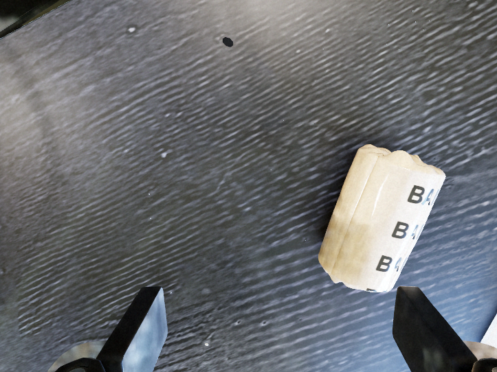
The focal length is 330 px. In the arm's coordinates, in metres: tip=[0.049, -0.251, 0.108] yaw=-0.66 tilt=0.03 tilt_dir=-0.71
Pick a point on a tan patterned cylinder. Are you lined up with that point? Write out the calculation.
Tan patterned cylinder: pixel (355, 243)
Going straight down, the gripper lands at: (268, 216)
Error right in the image ≈ 0.047 m
Error up in the image ≈ -0.002 m
Image right, in the arm's axes = (cos(yaw), sin(yaw)) = (cos(-0.66), sin(-0.66)) = (0.790, -0.613)
Image up, in the arm's axes = (-sin(yaw), cos(yaw)) = (0.613, 0.790)
Move = error right × image right + error up × image up = 0.047 × (0.790, -0.613) + (-0.002) × (0.613, 0.790) = (0.036, -0.030) m
New position = tip + move = (0.049, -0.251) + (0.036, -0.030) = (0.085, -0.281) m
Length of the move = √(0.036² + (-0.030)²) = 0.047 m
Lined up (within 0.02 m)? 0.047 ≥ 0.02, so no
